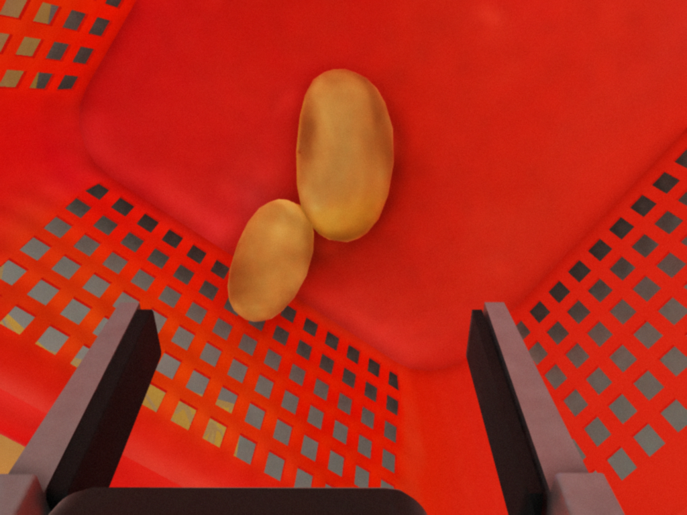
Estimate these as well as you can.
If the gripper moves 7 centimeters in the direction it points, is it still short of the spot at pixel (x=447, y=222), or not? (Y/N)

Y

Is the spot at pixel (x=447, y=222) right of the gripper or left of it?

right

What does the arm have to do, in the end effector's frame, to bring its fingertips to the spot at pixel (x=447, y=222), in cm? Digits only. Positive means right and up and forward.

(4.5, -2.6, 9.8)

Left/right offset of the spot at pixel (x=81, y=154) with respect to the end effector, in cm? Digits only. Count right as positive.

-8.4

